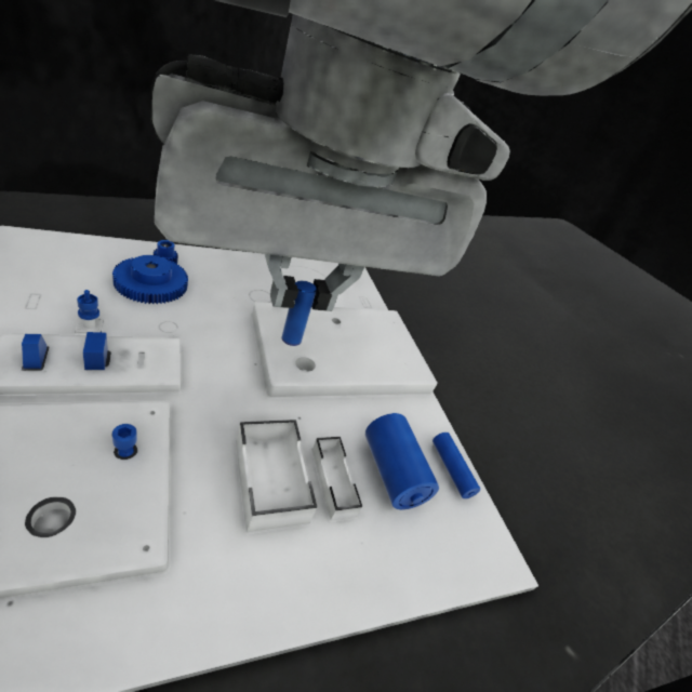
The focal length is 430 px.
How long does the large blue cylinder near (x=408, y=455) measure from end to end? approximately 6.4 centimetres
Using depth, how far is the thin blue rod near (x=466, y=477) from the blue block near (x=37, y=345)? approximately 30.5 centimetres
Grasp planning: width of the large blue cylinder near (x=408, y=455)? approximately 3.3 centimetres
